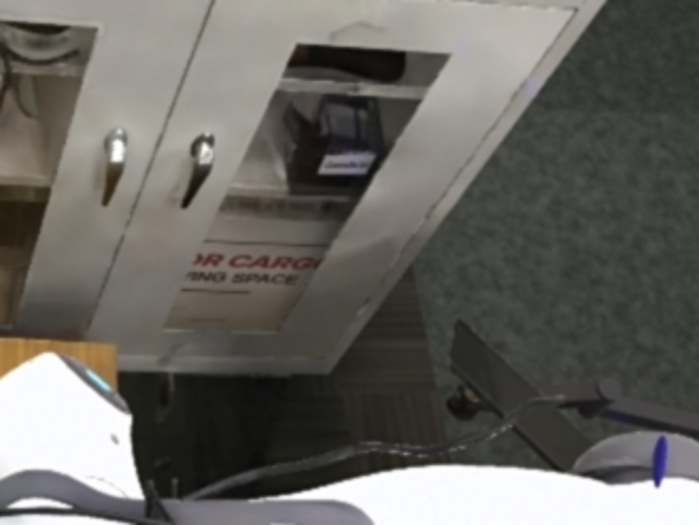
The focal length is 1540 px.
From where the camera stands, is the cabinet door located at (341, 94) or point (402, 217) closer?
A: point (402, 217) B: the cabinet door located at (341, 94)
B: the cabinet door located at (341, 94)
In this picture, how far from the camera is point (213, 390)?
A: 5 ft B: 9 ft C: 3 ft D: 15 ft
B: 9 ft
Figure out whether point (1, 328) or point (466, 3) is nearer the camera.
A: point (1, 328) B: point (466, 3)
B: point (466, 3)
How far is point (423, 398) from me, looking through this camera?
A: 9 ft B: 24 ft C: 15 ft D: 5 ft
A: 9 ft
